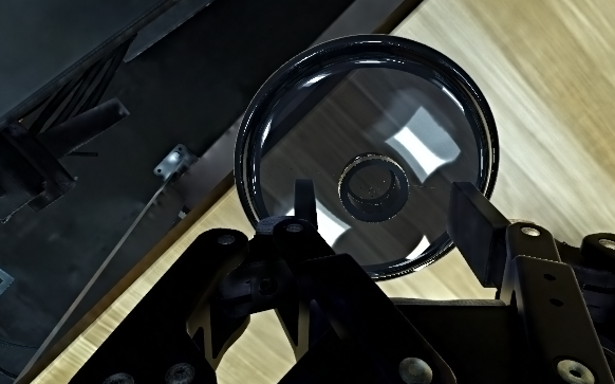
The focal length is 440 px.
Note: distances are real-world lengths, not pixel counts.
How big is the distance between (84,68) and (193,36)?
2.583 ft

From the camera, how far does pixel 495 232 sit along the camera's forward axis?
0.135 meters

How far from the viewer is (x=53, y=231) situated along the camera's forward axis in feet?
3.480

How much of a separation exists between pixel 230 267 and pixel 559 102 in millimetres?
171

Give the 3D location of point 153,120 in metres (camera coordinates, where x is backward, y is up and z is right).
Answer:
(-0.949, 0.163, -0.343)

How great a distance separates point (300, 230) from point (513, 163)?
13.6 centimetres

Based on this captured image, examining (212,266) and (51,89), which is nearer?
(212,266)

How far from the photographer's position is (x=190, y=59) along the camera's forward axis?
0.895m

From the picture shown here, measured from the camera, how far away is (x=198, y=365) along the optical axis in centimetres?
7.8

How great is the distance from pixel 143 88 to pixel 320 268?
929mm

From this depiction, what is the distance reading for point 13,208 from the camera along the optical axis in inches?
8.60

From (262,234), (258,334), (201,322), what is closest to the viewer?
(201,322)

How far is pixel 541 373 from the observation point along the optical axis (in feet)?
0.244

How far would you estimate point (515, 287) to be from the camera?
0.102m

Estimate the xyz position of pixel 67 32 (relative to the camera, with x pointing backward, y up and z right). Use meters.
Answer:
(-0.139, 0.054, -0.081)

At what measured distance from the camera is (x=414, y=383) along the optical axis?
0.233 feet

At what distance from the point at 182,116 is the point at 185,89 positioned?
0.063m

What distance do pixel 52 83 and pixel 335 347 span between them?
0.130m

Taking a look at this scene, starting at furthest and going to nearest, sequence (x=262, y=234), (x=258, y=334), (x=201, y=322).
1. (x=258, y=334)
2. (x=262, y=234)
3. (x=201, y=322)

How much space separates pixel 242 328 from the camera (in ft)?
0.400

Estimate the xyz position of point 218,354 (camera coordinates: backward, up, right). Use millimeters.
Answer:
(-112, -39, -22)

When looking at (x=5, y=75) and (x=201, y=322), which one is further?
(x=5, y=75)
